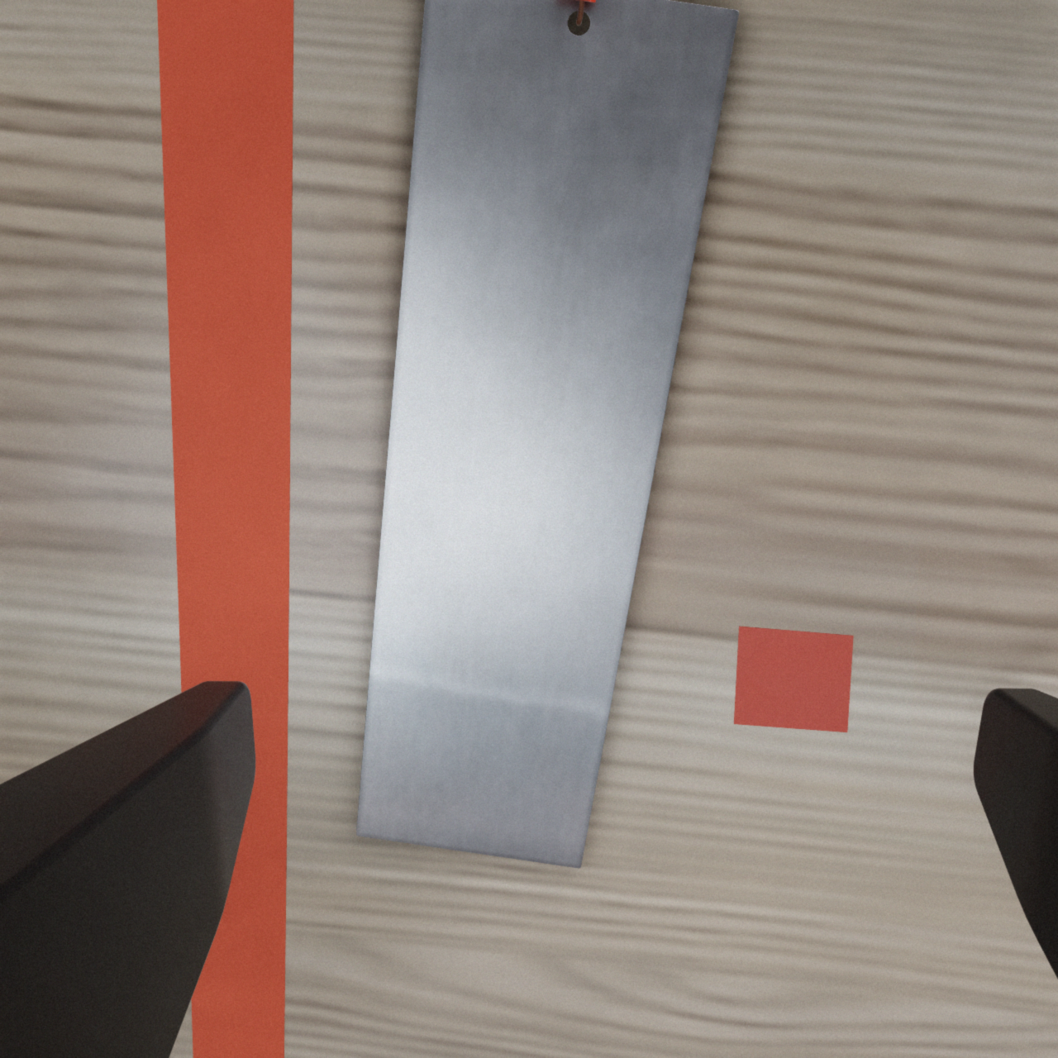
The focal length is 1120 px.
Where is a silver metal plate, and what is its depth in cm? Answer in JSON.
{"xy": [518, 569], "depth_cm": 19.1}
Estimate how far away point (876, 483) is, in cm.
18.4
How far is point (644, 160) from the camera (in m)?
0.164
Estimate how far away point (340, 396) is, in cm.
18.4
